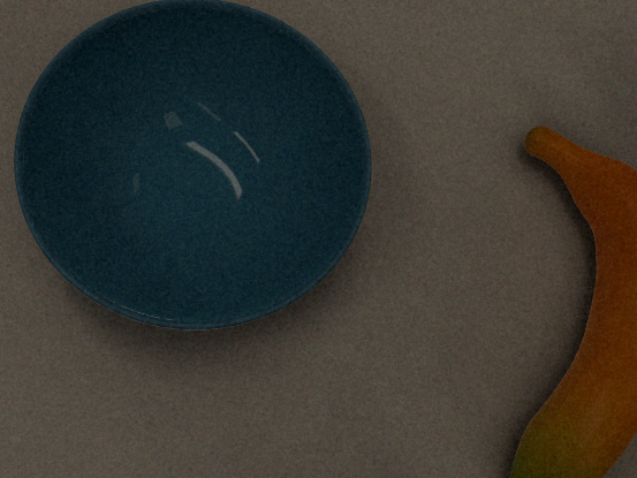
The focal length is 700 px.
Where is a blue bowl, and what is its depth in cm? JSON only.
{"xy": [201, 141], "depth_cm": 35.1}
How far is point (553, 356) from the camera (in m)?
0.347
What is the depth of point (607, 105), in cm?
39.4
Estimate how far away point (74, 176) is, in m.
0.319
